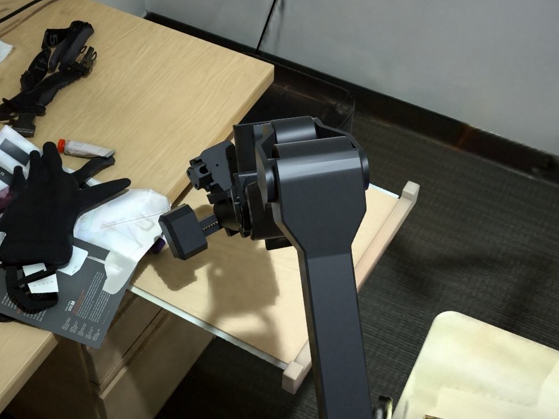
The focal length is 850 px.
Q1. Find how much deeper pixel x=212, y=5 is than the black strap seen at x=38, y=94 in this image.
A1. approx. 111 cm

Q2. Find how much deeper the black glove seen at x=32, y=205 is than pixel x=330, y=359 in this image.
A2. approx. 42 cm

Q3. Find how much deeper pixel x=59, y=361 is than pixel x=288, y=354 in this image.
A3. approx. 33 cm

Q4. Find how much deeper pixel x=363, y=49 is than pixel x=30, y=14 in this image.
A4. approx. 81 cm

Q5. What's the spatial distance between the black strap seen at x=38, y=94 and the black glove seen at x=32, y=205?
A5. approx. 25 cm

